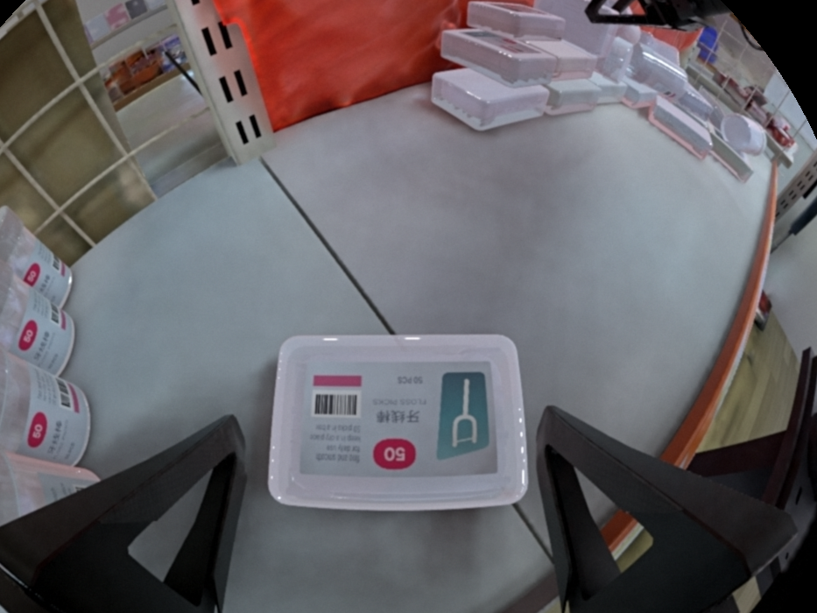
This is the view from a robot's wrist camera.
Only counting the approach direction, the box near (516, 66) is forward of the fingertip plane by 6.5 in.
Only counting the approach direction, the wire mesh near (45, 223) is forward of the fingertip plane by 3.4 in.
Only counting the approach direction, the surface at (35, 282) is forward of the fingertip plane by 2.2 in.
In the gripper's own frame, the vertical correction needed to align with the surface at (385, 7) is 7.5 in up.
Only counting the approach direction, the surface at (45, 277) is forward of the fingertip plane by 2.5 in.
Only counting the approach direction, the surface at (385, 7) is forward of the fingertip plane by 6.2 in.
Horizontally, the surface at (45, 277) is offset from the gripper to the left.
